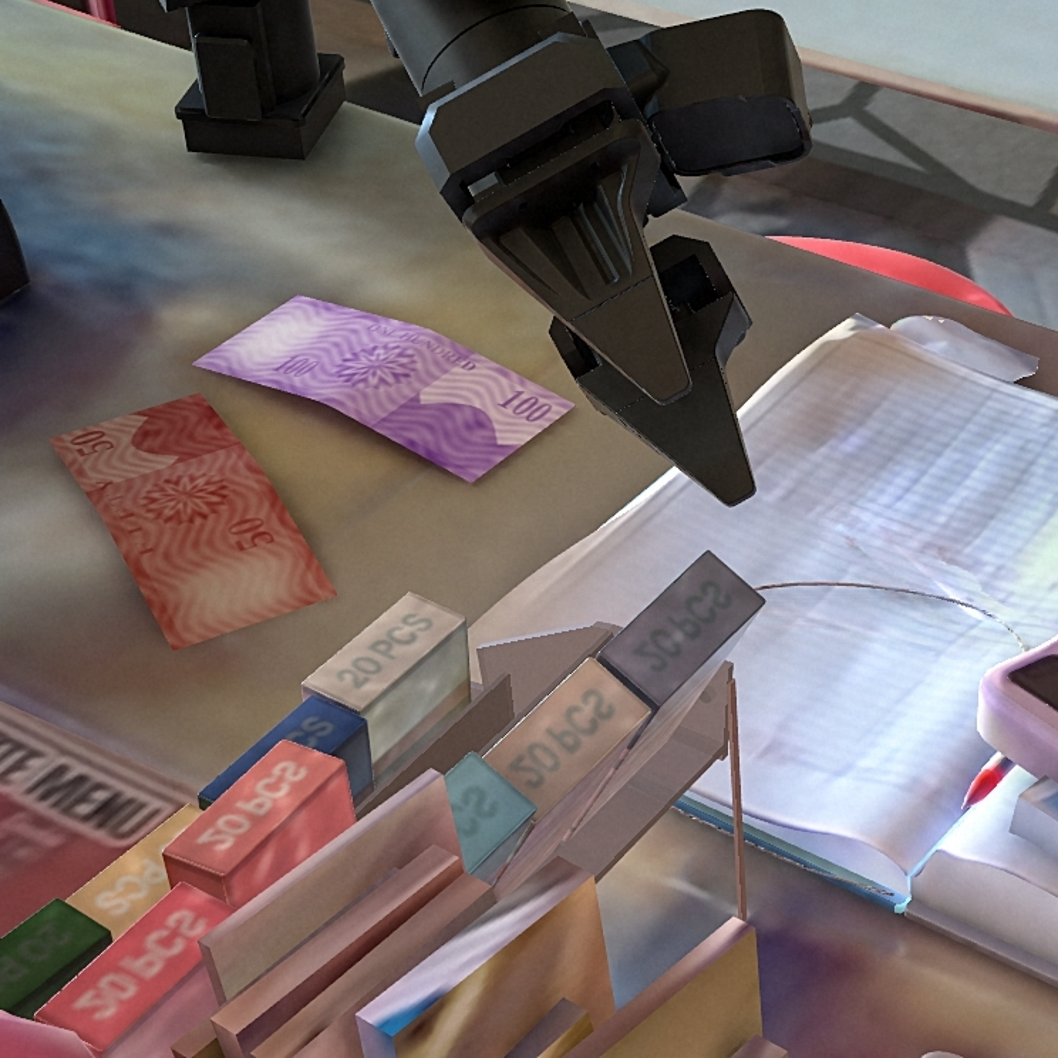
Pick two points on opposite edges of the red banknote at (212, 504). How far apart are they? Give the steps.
Physical size ≈ 6.7 cm
Opposite edges: (123, 557), (264, 474)
Apparent size = √((264 - 123)² + (557 - 474)²) = 164 px
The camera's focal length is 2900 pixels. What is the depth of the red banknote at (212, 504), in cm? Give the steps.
Distance from the camera = focal length × physical size / apparent size = 2900 × 6.7 / 164 = 118.5 cm
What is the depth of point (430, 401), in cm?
117.8
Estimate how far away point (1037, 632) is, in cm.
102.4
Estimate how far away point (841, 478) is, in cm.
111.5
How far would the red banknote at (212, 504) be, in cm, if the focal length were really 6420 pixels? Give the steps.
Distance from the camera = focal length × physical size / apparent size = 6420 × 6.7 / 164 = 262.3 cm
